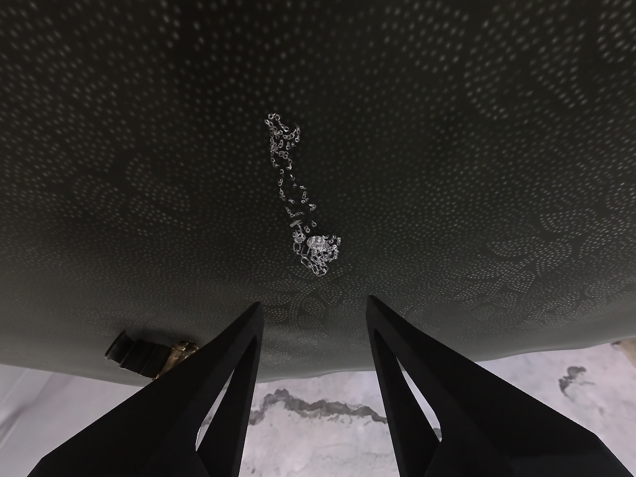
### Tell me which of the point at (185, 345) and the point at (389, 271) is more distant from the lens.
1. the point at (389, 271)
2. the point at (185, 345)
2. the point at (185, 345)

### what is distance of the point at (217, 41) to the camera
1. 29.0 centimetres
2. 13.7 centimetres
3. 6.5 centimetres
3. 6.5 centimetres

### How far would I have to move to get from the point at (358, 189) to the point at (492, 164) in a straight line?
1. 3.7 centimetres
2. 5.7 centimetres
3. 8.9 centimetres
2. 5.7 centimetres

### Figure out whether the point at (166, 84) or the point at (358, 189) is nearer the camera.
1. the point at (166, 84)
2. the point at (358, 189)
1. the point at (166, 84)

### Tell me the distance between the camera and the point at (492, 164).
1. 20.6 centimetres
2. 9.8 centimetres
2. 9.8 centimetres

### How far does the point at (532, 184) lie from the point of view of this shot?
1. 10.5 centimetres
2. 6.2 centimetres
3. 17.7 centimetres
1. 10.5 centimetres

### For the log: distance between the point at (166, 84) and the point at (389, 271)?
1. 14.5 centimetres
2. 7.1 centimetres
1. 14.5 centimetres

